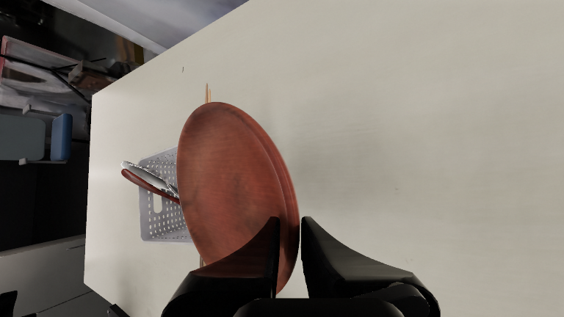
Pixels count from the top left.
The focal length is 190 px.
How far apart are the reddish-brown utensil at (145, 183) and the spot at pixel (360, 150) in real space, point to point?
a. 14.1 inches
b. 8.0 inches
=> a. 14.1 inches
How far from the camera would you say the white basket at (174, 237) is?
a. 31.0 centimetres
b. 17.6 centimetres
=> a. 31.0 centimetres
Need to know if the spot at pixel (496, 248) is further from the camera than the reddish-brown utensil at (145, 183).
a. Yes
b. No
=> b. No
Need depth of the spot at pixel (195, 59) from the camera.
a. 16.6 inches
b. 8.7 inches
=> a. 16.6 inches
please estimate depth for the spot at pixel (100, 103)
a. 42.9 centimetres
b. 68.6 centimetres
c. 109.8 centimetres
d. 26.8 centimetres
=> b. 68.6 centimetres
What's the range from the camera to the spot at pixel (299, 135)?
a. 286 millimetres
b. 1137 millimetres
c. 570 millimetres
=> a. 286 millimetres
